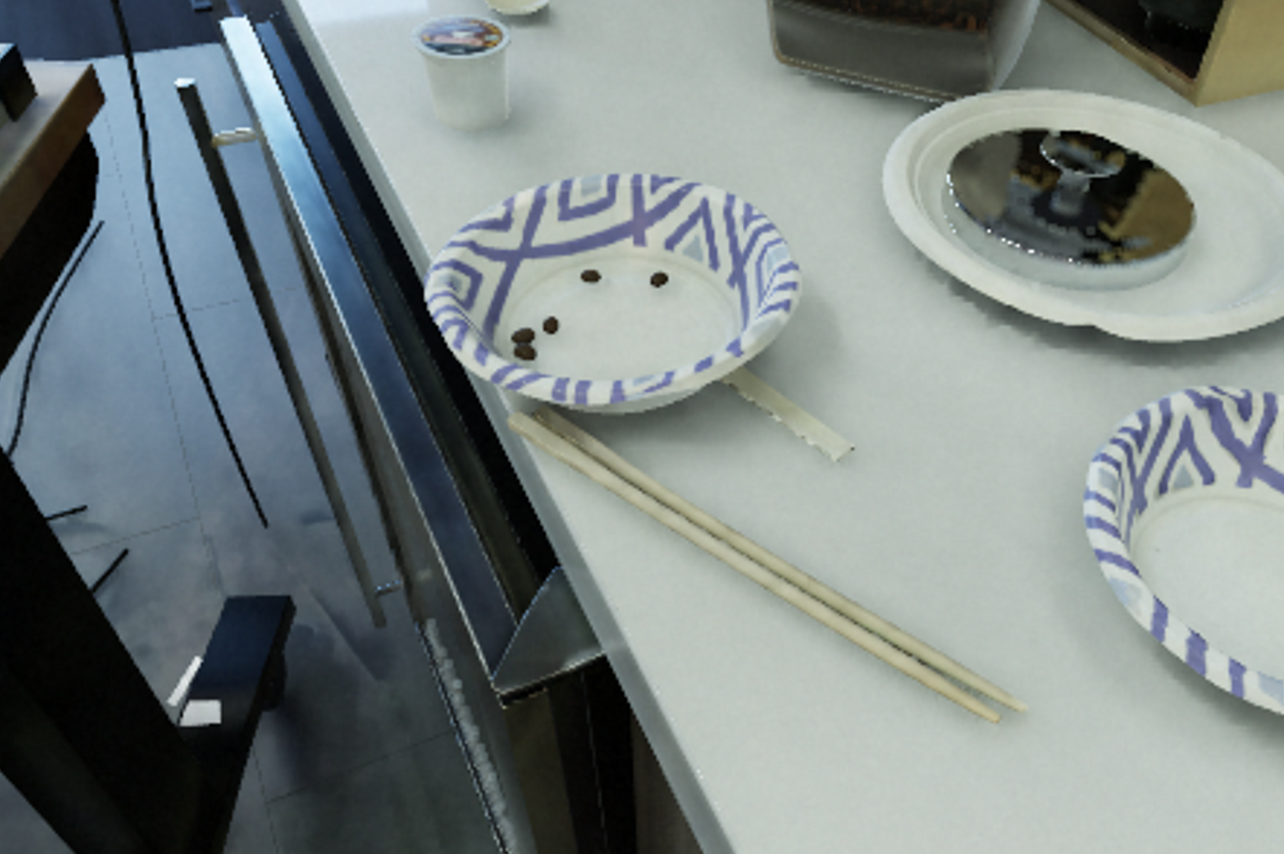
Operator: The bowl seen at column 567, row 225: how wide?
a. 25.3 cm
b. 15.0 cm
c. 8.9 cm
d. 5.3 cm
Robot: b.
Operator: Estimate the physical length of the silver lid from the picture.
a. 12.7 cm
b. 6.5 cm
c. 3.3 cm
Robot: a.
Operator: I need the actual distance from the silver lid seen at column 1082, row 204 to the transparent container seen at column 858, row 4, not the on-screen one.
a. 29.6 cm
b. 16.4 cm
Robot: b.
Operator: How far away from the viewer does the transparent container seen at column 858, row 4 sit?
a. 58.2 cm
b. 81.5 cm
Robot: a.
